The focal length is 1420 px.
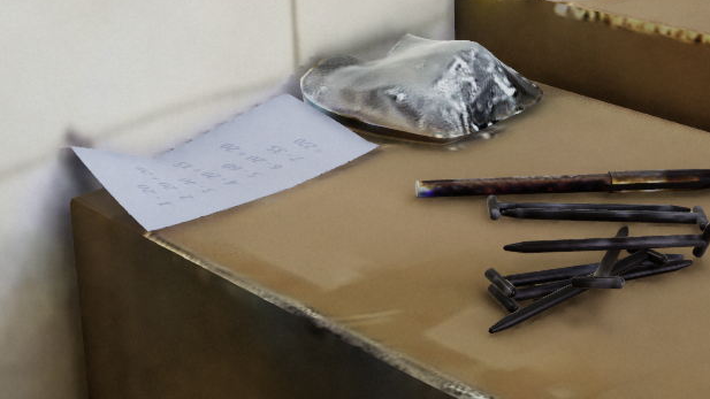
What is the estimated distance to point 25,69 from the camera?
616 mm

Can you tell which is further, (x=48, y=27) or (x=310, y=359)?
(x=48, y=27)

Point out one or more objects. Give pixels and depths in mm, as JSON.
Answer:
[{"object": "long thin rod", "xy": [598, 182], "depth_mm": 643}, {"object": "white handwritten note", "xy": [233, 176], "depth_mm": 659}]

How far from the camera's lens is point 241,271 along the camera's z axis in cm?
57.2

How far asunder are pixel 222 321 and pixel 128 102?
138mm

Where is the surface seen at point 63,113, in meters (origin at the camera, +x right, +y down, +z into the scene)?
(-0.131, -0.039, 0.637)

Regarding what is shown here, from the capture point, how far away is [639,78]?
2.484ft

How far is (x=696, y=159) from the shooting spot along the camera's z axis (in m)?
0.69

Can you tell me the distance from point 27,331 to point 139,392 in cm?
6.0

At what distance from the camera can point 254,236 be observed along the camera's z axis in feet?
1.98

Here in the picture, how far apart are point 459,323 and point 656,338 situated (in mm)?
73

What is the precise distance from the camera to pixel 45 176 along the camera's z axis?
638 mm

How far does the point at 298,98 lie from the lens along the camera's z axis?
2.456 ft

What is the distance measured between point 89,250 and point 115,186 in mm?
36

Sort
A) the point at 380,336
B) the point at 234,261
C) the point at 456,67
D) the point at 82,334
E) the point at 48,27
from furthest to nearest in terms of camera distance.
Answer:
the point at 456,67 → the point at 82,334 → the point at 48,27 → the point at 234,261 → the point at 380,336

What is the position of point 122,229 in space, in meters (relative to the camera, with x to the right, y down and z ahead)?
(-0.101, 0.013, 0.614)

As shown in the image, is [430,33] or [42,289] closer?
[42,289]

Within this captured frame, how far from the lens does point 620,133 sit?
2.355ft
